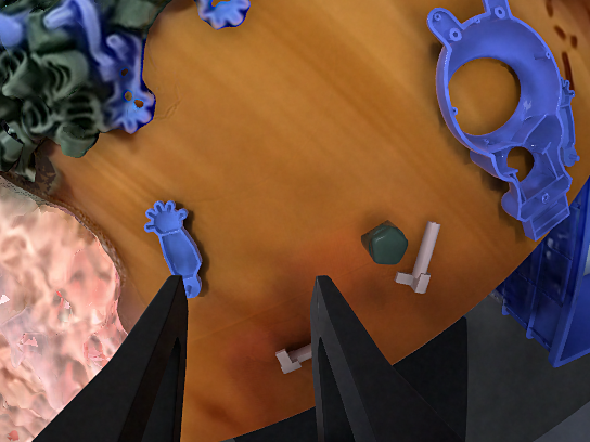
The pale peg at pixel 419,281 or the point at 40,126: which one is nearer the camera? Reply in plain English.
The point at 40,126 is in front.
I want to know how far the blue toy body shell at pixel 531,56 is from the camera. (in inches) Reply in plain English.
Somewhere near 5.5 inches.
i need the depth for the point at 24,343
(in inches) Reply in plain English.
About 4.7 inches.
